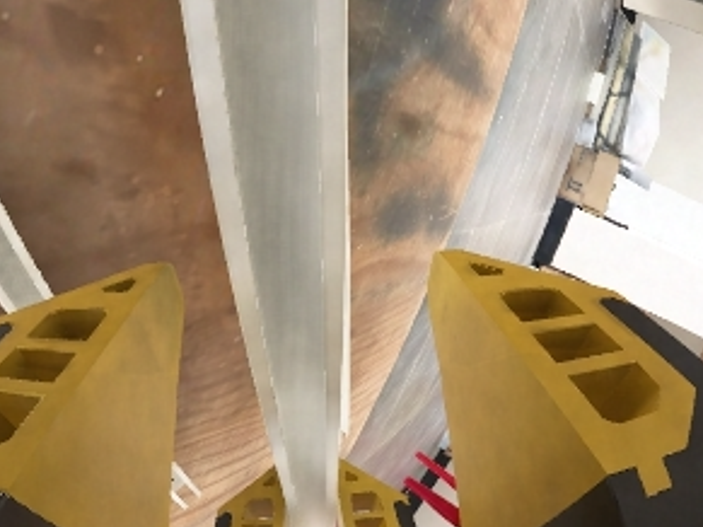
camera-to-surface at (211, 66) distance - 0.049 metres
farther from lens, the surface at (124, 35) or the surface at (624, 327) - the surface at (124, 35)
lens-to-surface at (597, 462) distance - 0.041 metres
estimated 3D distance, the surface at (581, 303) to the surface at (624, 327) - 0.009 metres
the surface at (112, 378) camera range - 0.062 metres
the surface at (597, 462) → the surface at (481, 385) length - 0.033 metres
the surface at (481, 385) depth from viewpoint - 0.074 metres
